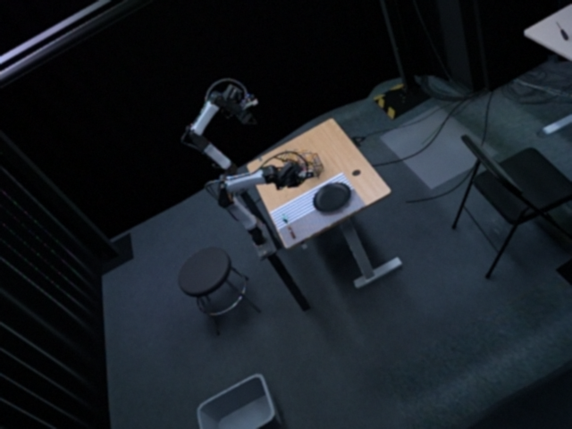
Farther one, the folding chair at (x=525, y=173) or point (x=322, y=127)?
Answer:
point (x=322, y=127)
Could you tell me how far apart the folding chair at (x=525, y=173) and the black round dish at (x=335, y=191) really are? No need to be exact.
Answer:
1.0 metres
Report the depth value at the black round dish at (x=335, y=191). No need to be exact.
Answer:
2.7 metres
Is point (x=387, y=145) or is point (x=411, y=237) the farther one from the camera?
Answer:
point (x=387, y=145)
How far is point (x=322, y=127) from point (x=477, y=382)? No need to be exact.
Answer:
1.6 metres
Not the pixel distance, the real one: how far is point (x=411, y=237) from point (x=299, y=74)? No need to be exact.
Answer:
1.6 metres
